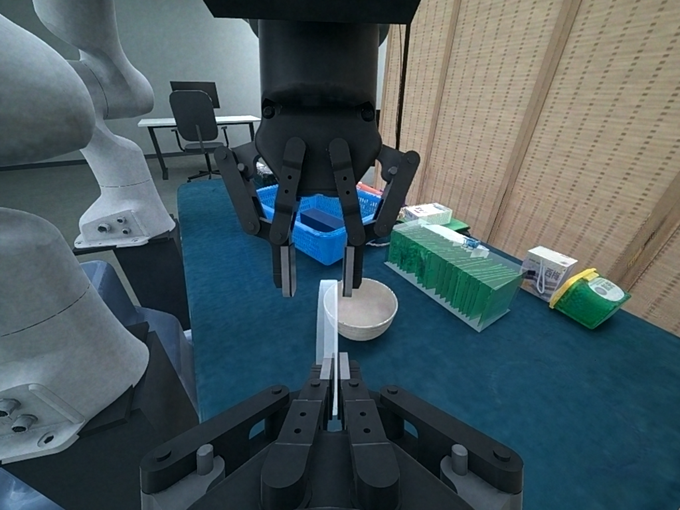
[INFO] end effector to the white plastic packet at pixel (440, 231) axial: 38.1 centimeters.
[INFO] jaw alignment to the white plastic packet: Right: 20.8 centimeters and up: 10.3 centimeters.
